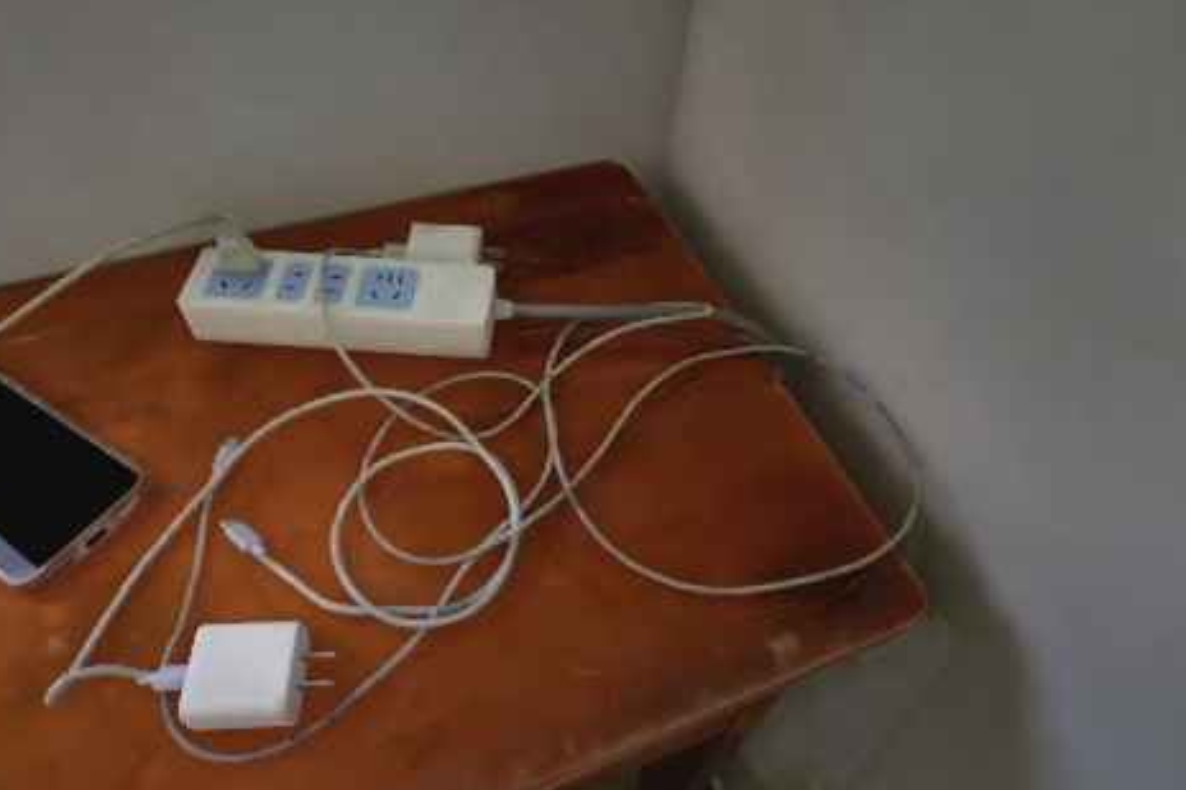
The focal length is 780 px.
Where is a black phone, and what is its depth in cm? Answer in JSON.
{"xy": [16, 522], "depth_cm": 38.5}
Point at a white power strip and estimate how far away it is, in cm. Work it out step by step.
Position in the image: (463, 320)
Endpoints: (414, 355), (421, 260)
Size in pixels = sqrt((421 - 414)^2 + (355 - 260)^2) = 95 px
True size: about 5.9 cm
Distance = focal length * true size / size in pixels = 780 * 5.9 / 95 = 48.4 cm
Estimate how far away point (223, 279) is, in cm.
46.7
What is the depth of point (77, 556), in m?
0.384
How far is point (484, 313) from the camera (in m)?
0.461
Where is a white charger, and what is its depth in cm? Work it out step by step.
Position in the image: (438, 241)
Endpoints: (409, 239), (500, 250)
Size in pixels = sqrt((500 - 409)^2 + (250 - 239)^2) = 92 px
True size: about 5.9 cm
Distance = focal length * true size / size in pixels = 780 * 5.9 / 92 = 50.0 cm
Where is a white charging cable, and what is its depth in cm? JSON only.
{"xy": [62, 681], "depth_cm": 32.4}
